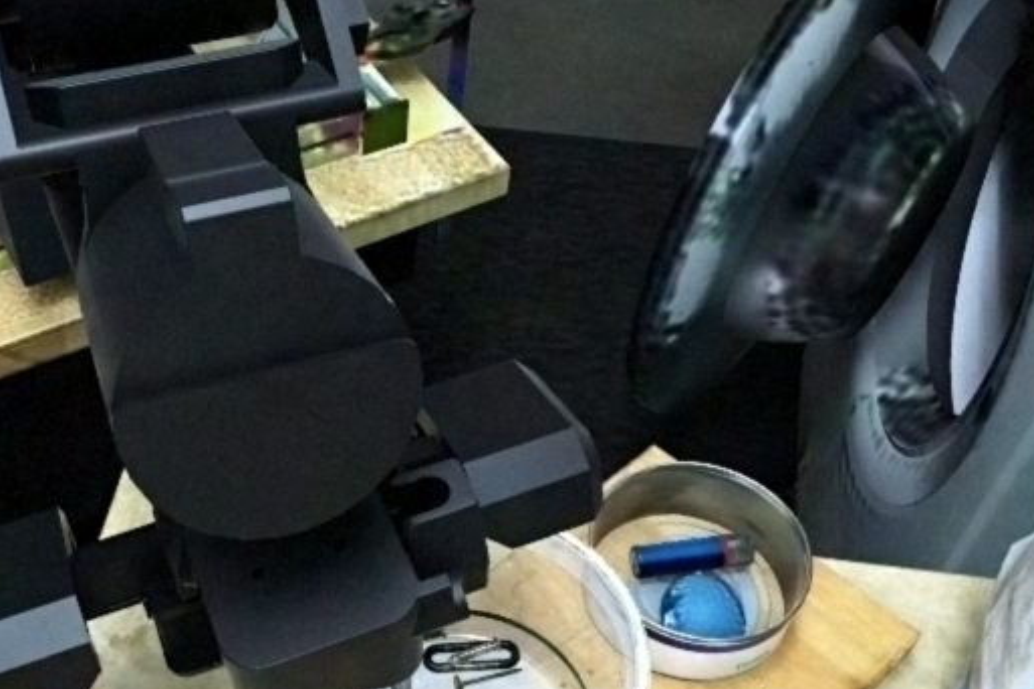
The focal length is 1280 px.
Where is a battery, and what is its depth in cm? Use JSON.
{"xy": [702, 548], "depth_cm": 52.2}
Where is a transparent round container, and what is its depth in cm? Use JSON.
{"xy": [589, 629], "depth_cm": 45.4}
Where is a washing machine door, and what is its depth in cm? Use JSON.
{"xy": [819, 91], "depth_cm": 109.3}
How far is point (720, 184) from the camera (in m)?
1.054
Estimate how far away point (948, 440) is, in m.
1.167
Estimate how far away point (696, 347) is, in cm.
123.4
